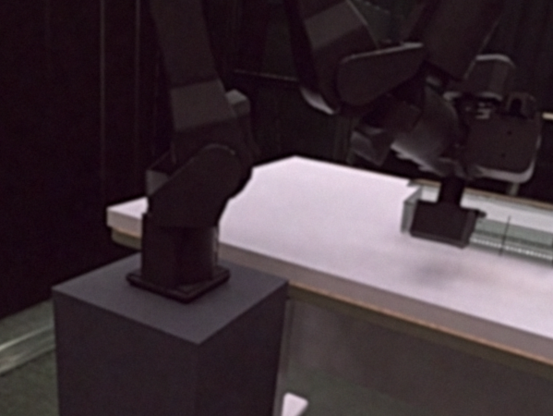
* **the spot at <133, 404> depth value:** 0.4 metres
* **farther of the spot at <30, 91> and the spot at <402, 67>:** The spot at <30, 91>
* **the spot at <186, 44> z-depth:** 0.4 metres
